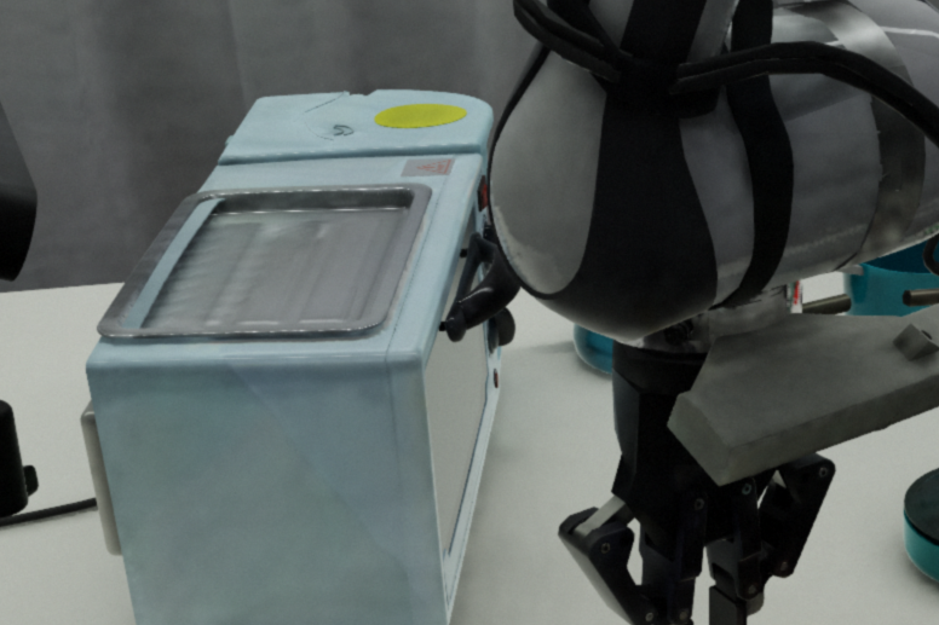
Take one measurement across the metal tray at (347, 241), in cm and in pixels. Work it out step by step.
Real size ≈ 16.0 cm
Edge pixels: (137, 264), (408, 257)
Size in the image = √((408 - 137)² + (264 - 257)²) = 271 px
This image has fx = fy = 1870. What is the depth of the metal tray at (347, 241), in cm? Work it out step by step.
Depth = focal length · real size / size in the image = 1870 · 16.0 / 271 = 110.4 cm
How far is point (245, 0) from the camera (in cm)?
171.2
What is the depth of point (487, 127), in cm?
125.5
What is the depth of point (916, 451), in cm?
122.0
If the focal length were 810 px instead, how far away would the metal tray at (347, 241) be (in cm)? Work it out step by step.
Depth = focal length · real size / size in the image = 810 · 16.0 / 271 = 47.8 cm
